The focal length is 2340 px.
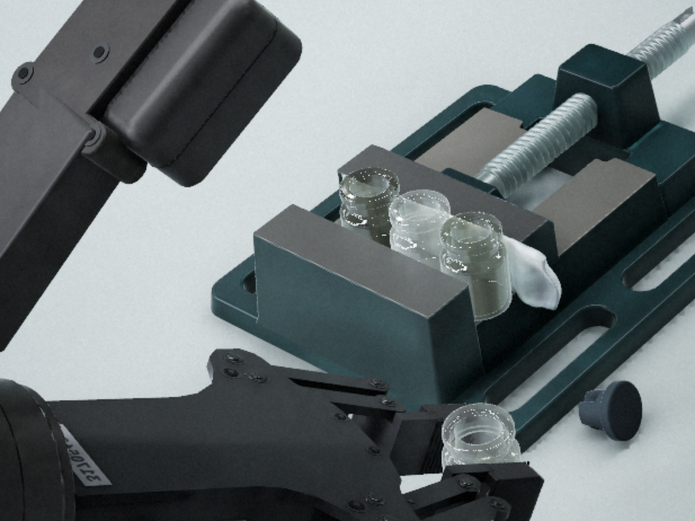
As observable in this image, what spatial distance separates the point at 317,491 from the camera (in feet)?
1.877

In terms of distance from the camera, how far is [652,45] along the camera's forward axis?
83.7 centimetres

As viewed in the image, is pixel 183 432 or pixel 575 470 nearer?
pixel 183 432

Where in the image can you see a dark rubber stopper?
[596,409]

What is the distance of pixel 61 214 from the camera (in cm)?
50.2

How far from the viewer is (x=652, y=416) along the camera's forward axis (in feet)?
2.425

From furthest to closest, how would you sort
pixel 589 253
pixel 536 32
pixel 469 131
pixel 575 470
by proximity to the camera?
pixel 536 32 > pixel 469 131 > pixel 589 253 > pixel 575 470

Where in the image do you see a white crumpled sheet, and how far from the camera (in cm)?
[525,261], 73.8 cm

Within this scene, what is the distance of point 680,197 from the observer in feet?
2.646

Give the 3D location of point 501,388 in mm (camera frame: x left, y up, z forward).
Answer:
(-50, -41, 751)

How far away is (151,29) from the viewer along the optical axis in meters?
0.501

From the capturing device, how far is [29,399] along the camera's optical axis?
0.540 meters

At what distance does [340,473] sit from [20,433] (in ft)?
0.300

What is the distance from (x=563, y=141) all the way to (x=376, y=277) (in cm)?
10.2

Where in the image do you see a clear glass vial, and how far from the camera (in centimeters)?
[487,281], 73.6 centimeters

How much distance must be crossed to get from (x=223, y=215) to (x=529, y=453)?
0.577 feet

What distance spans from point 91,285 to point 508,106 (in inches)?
6.43

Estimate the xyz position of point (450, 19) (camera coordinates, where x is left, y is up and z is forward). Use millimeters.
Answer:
(-41, 97, 938)

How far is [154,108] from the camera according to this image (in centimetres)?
49.6

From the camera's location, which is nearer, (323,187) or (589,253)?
(589,253)
